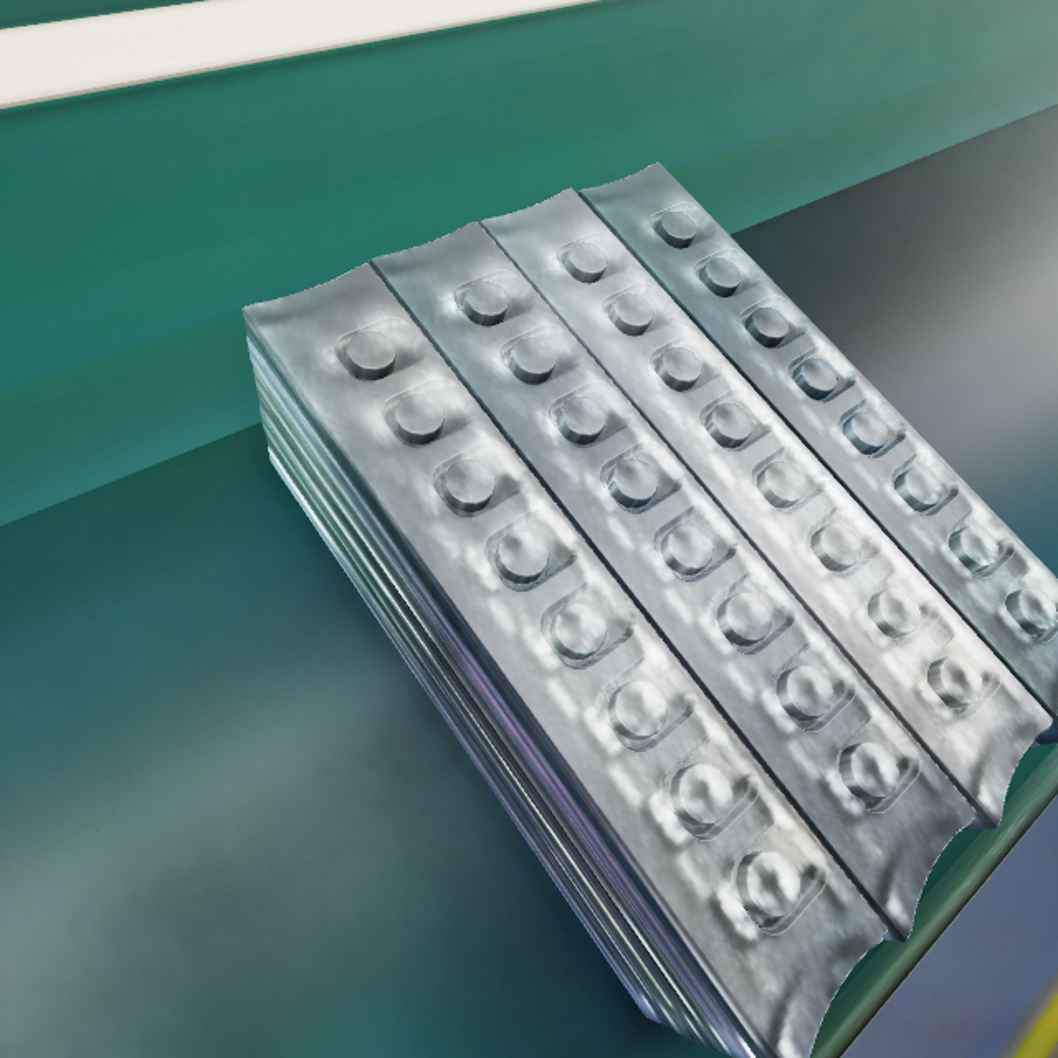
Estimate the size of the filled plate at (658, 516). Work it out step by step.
Real span ~ 18.3 cm
Edge pixels: (442, 236), (929, 875)
Span in pixels = sqrt((929 - 442)**2 + (875 - 236)**2) = 803 px
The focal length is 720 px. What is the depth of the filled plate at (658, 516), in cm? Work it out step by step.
Depth = focal length * real span / span in pixels = 720 * 18.3 / 803 = 16.4 cm
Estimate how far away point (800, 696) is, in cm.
15.3
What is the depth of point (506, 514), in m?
0.157
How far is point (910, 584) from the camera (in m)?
0.178
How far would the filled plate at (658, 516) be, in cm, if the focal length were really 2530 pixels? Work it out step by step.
Depth = focal length * real span / span in pixels = 2530 * 18.3 / 803 = 57.7 cm
